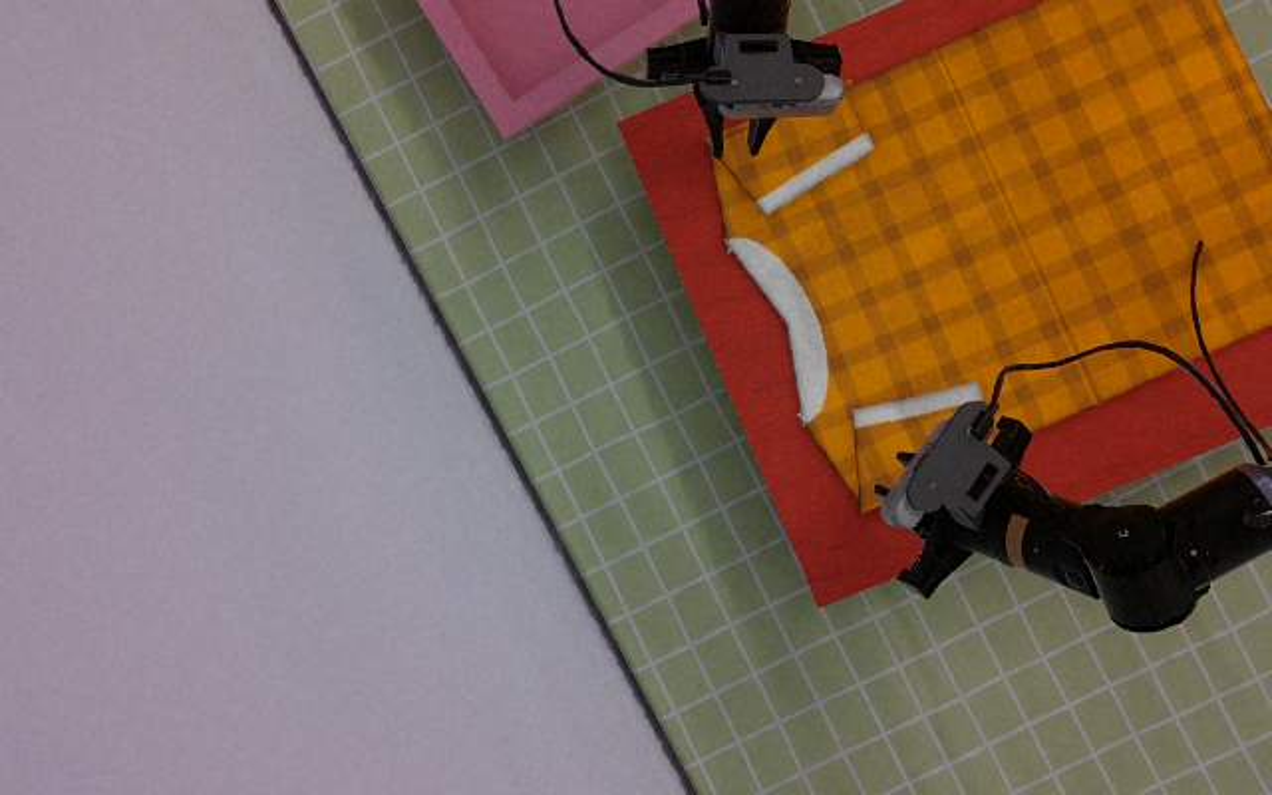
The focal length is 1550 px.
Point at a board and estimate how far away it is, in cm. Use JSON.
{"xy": [762, 368], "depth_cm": 126.3}
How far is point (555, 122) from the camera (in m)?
1.363
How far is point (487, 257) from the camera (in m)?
1.362
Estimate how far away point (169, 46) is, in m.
0.915
